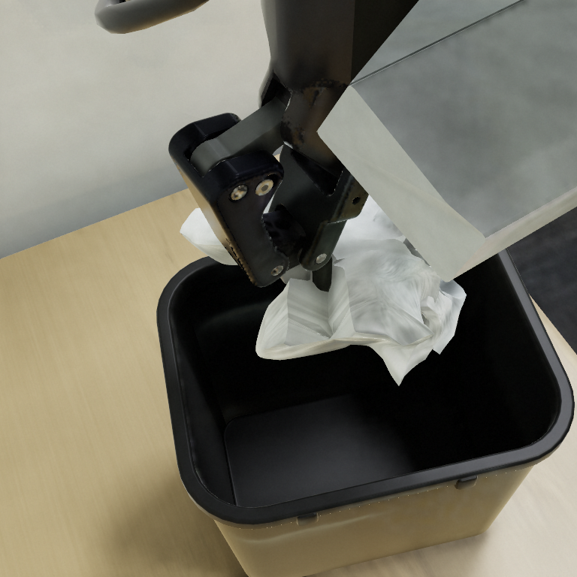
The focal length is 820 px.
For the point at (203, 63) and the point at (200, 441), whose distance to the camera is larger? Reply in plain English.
Ranking the point at (203, 63) and the point at (200, 441) by depth, the farther comes out as the point at (203, 63).

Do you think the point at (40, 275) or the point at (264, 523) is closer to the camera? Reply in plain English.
Of the point at (40, 275) and the point at (264, 523), the lower depth value goes to the point at (264, 523).

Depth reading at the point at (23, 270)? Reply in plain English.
The point at (23, 270) sits 0.647 meters from the camera.

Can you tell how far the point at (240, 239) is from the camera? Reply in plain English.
In camera coordinates, the point at (240, 239) has a depth of 0.246 meters.

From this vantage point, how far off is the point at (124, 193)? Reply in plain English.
The image puts the point at (124, 193) at a depth of 0.687 meters.

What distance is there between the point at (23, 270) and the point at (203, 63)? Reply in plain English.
Measured point to point, the point at (23, 270) and the point at (203, 63) are 0.215 meters apart.

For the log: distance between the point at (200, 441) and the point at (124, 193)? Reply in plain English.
Straight-line distance, the point at (200, 441) to the point at (124, 193): 0.314 meters.

